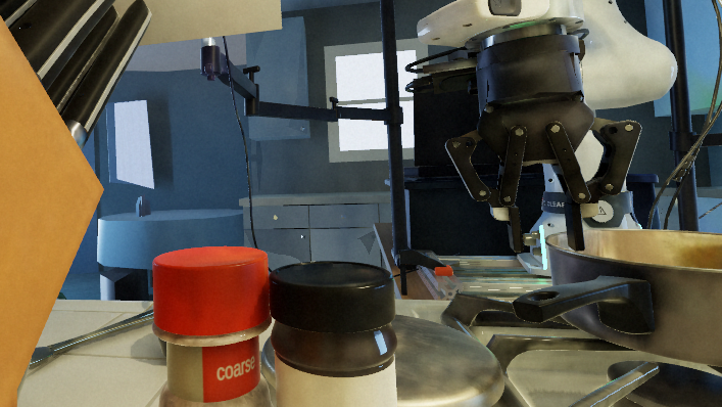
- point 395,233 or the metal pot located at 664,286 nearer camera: metal pot located at 664,286
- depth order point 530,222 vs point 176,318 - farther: point 530,222
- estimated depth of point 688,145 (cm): 107.3
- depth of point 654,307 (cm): 34.0
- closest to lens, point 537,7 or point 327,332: point 327,332
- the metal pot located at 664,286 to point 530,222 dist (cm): 82.3
